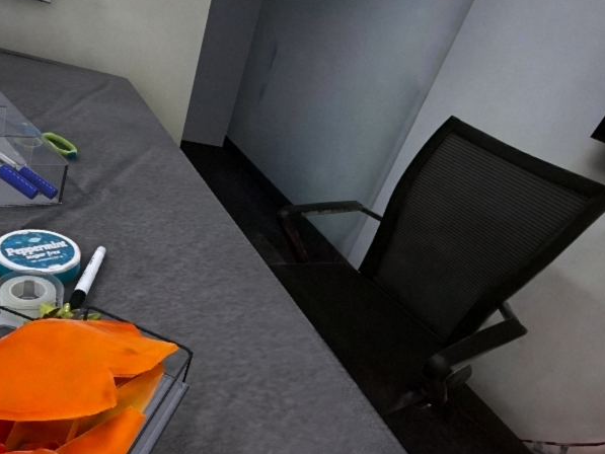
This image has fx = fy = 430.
The chair at (467, 199) or the spot at pixel (164, 228): which one is nearer the camera?
The spot at pixel (164, 228)

From the camera, how far is the spot at pixel (445, 88)?
185.4 centimeters

how far is it the chair at (467, 199) to the spot at pixel (164, 228)
82.3 centimeters

